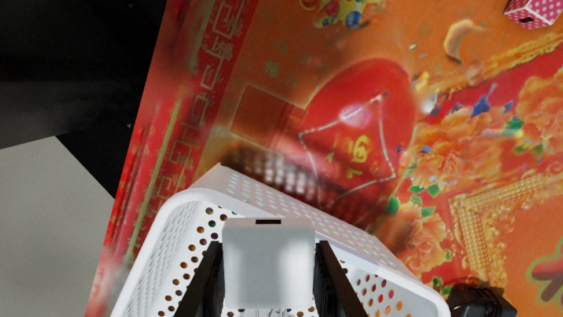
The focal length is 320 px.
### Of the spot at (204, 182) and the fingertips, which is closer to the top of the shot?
the spot at (204, 182)

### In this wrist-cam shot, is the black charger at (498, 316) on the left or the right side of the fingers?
right

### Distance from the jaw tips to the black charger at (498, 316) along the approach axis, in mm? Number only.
127

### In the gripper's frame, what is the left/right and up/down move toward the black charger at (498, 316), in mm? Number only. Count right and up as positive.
(236, -135)

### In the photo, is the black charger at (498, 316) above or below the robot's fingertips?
below

